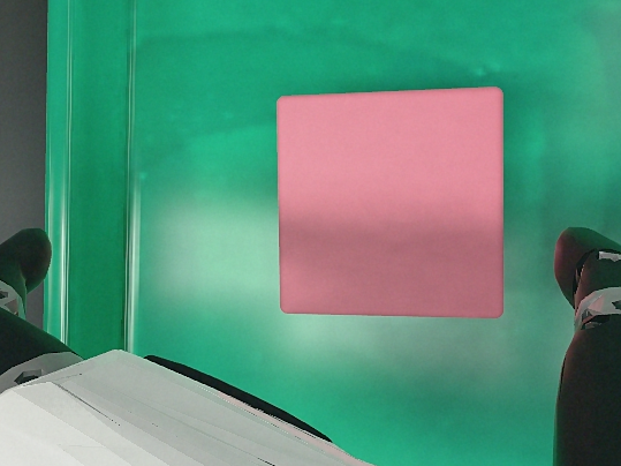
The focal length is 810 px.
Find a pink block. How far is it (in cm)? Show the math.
Position in the image: (345, 167)
Edges: (389, 91), (389, 316)
Apparent size = 316 − 91 = 225 px
Real size ≈ 5.8 cm
Distance = focal length × real size ÷ apparent size = 810 × 5.8 ÷ 225 = 20.9 cm
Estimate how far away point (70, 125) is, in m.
0.268
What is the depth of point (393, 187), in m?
0.211
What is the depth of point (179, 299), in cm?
29.0
